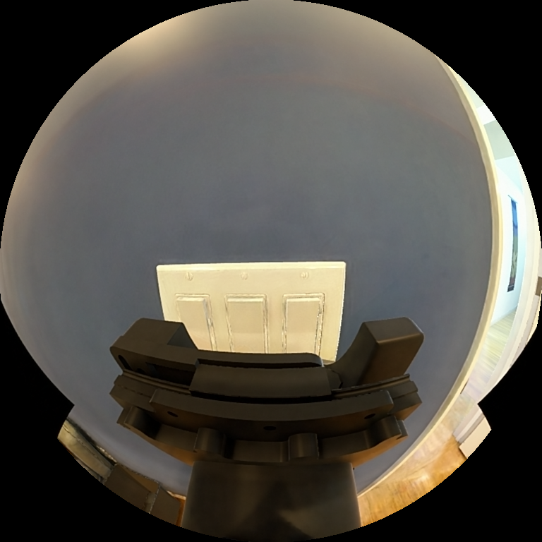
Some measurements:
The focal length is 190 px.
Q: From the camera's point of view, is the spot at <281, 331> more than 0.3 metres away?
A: no
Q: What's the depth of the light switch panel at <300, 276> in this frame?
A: 0.142 metres
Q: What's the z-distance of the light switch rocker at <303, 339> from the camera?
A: 0.149 metres
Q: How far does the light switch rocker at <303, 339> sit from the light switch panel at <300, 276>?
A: 0.054 metres
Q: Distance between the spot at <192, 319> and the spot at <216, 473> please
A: 0.131 metres
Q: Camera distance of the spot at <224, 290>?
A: 0.144 metres
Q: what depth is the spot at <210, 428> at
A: 0.028 metres
